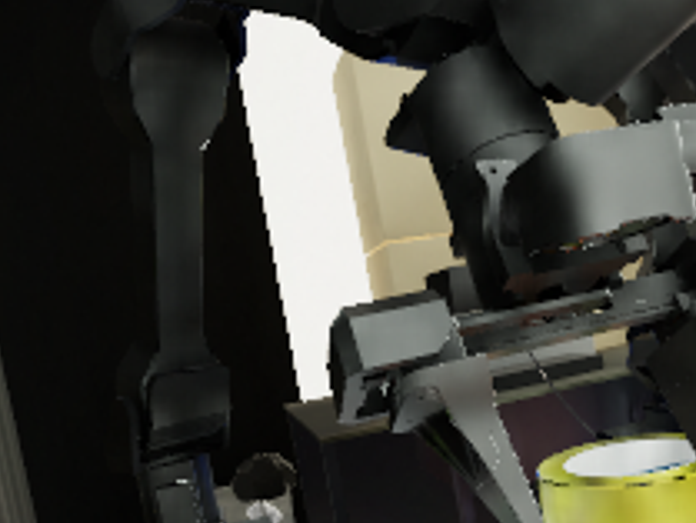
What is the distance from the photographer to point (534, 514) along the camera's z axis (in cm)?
22.4

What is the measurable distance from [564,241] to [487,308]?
68 millimetres

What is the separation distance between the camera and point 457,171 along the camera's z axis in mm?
288

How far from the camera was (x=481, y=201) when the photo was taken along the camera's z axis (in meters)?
0.275

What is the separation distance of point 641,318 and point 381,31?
16.8cm

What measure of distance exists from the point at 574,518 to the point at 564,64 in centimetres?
21.9

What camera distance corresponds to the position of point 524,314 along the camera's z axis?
0.826ft

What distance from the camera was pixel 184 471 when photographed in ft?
1.870

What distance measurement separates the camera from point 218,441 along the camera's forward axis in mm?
606

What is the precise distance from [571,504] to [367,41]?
243 mm

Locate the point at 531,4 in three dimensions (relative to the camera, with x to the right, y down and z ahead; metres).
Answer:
(0.069, -0.092, 0.262)

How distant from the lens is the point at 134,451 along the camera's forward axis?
21.82 inches

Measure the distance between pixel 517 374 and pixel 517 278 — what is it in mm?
1037

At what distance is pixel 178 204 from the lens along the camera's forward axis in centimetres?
54.3

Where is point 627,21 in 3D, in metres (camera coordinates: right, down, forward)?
(0.099, -0.082, 0.243)

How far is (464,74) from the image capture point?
0.972ft

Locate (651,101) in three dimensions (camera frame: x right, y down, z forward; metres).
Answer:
(0.307, -0.159, 0.688)
